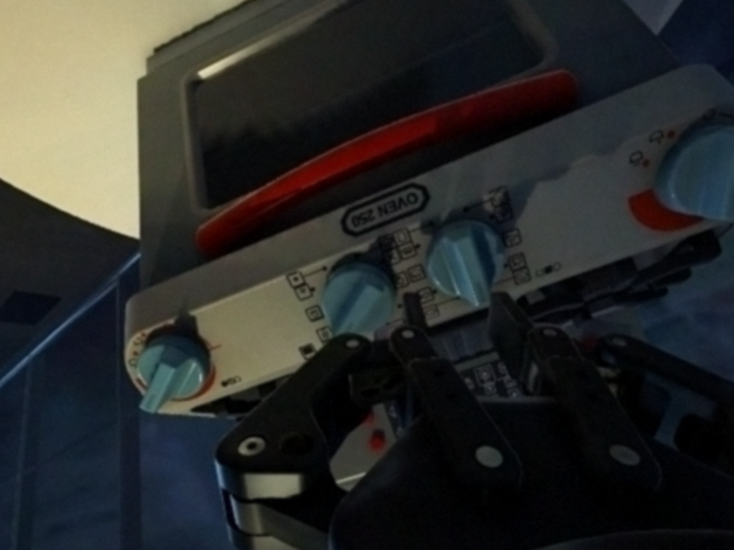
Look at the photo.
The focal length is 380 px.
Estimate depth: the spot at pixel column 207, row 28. around 0.39 m
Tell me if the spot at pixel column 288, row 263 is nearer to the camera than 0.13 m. no
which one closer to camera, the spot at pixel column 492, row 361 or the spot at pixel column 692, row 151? the spot at pixel column 692, row 151
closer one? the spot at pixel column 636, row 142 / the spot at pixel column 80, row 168 the spot at pixel column 636, row 142
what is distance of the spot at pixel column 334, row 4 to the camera around 0.33 m
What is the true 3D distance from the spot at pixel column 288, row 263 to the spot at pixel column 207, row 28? around 0.32 m
